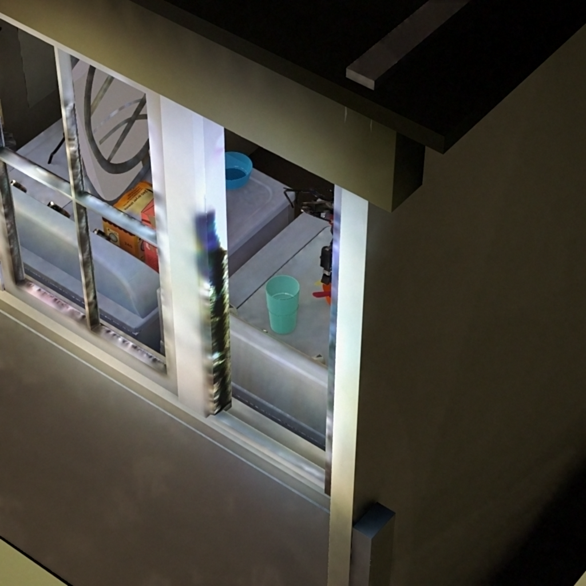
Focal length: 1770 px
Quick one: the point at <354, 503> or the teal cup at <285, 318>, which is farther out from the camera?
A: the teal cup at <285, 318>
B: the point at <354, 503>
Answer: A
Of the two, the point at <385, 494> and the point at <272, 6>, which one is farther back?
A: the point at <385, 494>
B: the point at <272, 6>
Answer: A
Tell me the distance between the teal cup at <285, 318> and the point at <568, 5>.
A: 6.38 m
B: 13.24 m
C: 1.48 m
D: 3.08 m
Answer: C
